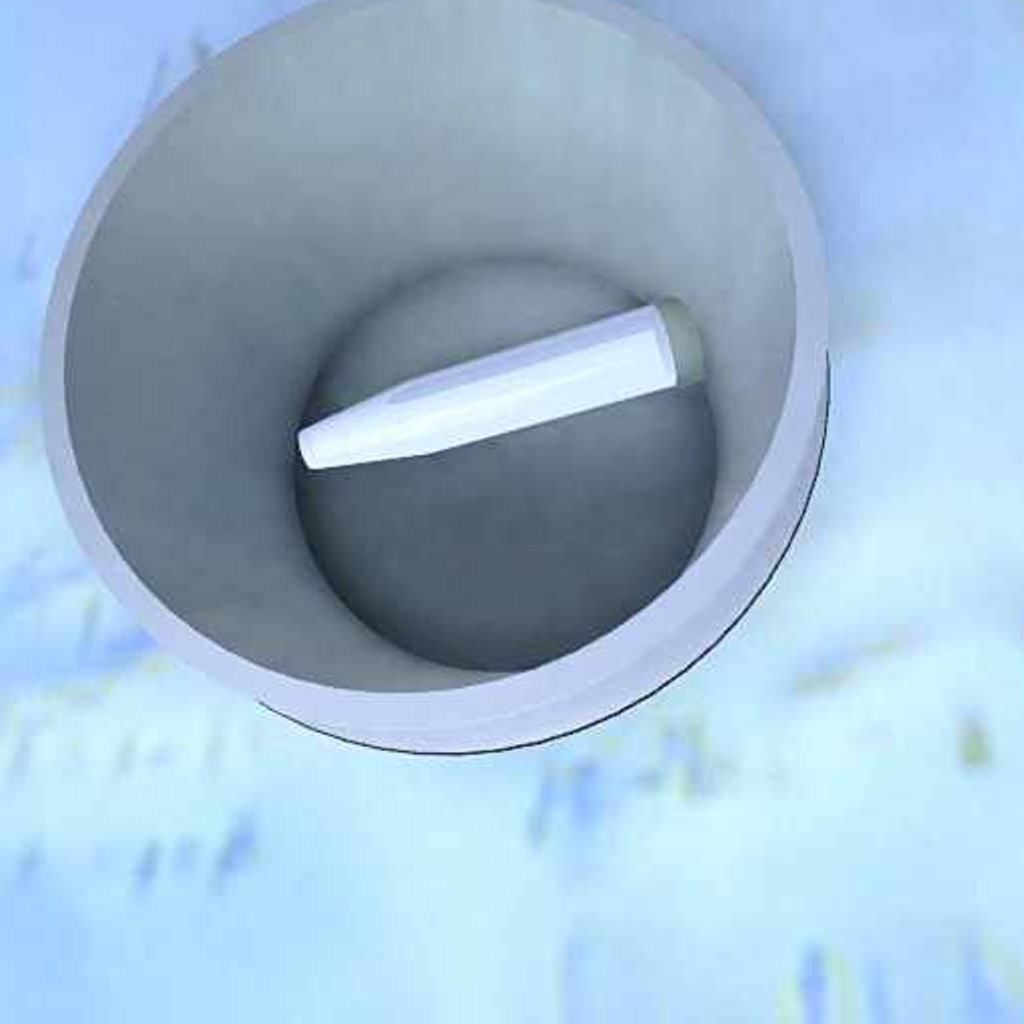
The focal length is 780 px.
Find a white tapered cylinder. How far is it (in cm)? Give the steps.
Pixel: (613, 348)
Edge pixels: (301, 453), (698, 334)
Apparent span = sqrt((698 - 301)^2 + (453 - 334)^2) = 414 px
True span: about 4.8 cm
Depth = focal length * true span / apparent span = 780 * 4.8 / 414 = 9.0 cm
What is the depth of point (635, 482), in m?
0.093
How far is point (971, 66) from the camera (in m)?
0.099
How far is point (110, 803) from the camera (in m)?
0.096
